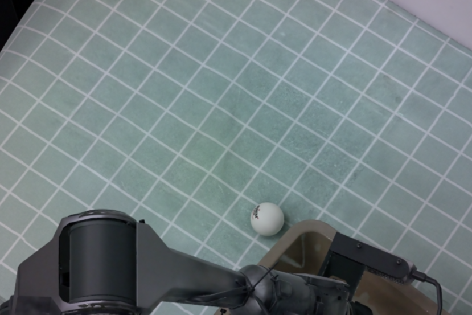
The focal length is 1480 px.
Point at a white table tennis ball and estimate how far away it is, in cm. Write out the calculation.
Position in the image: (266, 220)
Edge pixels: (250, 219), (283, 219)
Size in the image = 283 - 250 = 33 px
Real size ≈ 4.0 cm
Distance = focal length × real size / size in the image = 1480 × 4.0 / 33 = 179.4 cm
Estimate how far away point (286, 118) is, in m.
1.848
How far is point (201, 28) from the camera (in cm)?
190.6
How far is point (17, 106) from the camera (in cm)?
186.9
